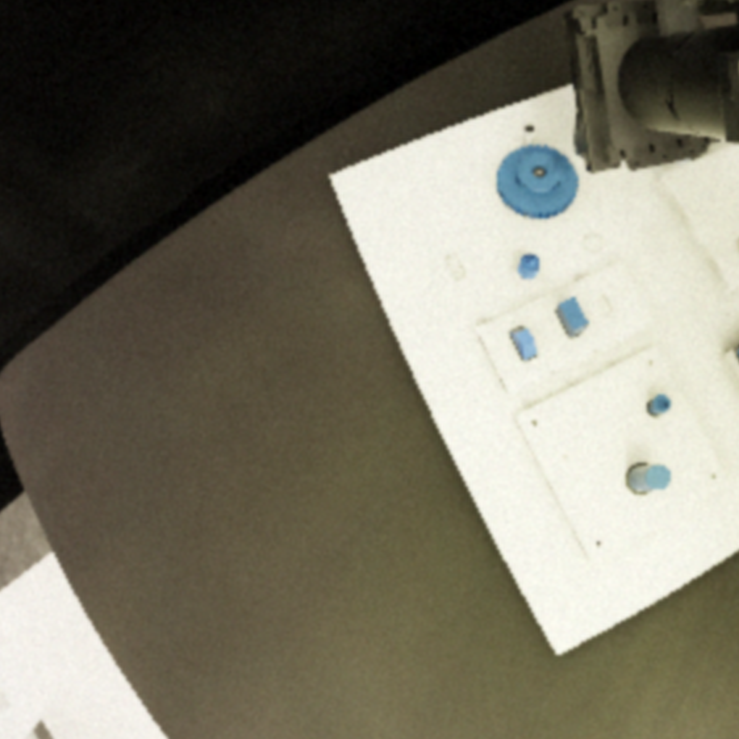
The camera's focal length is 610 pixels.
1. please estimate depth for the spot at x=482, y=222
A) 82 cm B) 43 cm C) 156 cm D) 22 cm
B
2. Range to the spot at x=106, y=351?
A) 47 cm B) 28 cm
A
3. Which is at a greater distance from the camera, the spot at x=729, y=364 or the spot at x=101, y=506?
A) the spot at x=101, y=506 B) the spot at x=729, y=364
A
4. Work out how far the spot at x=440, y=698 is from the camera's viewpoint.
A) 59 cm B) 37 cm C) 95 cm
B
5. In this picture, how far from the camera is the spot at x=611, y=266?
A) 25 cm B) 62 cm C) 40 cm
C
